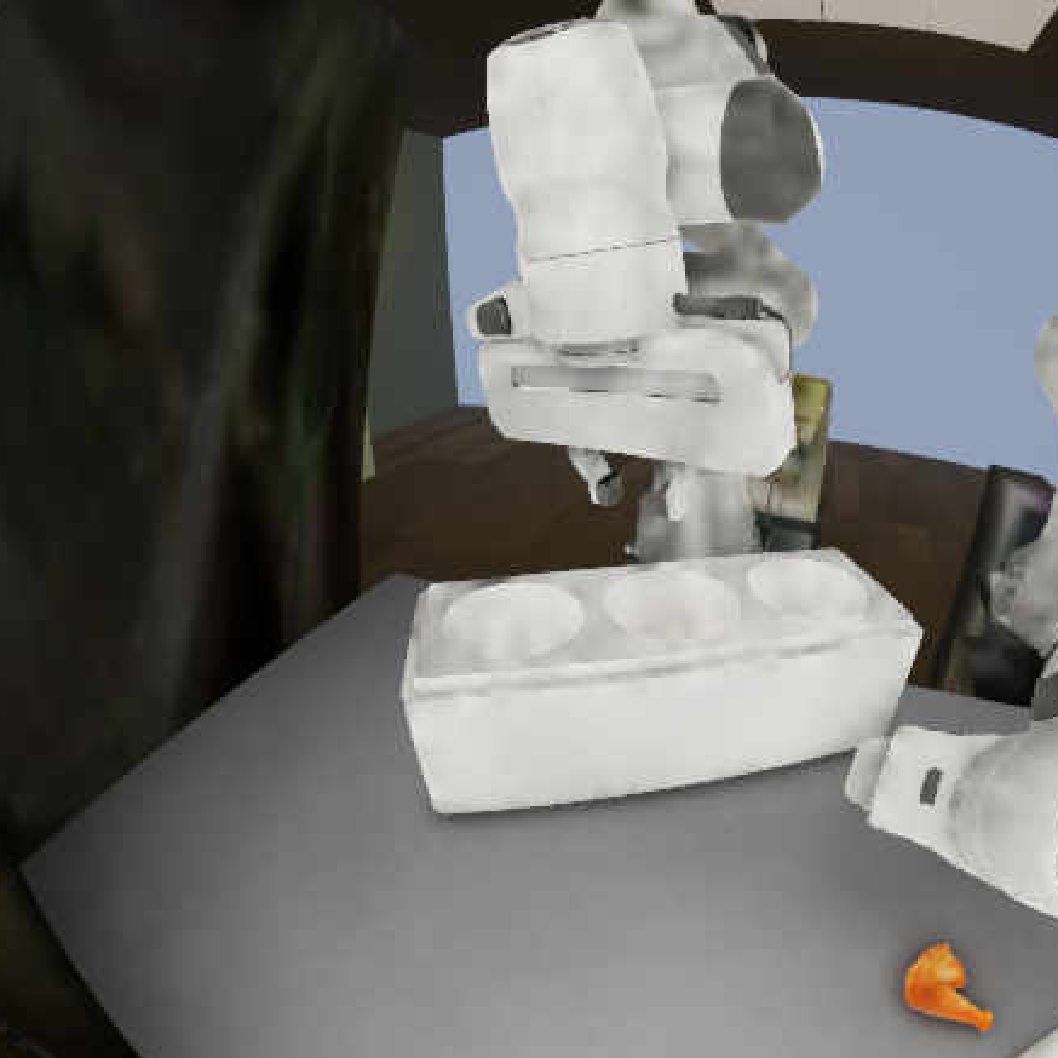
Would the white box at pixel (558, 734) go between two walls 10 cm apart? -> no
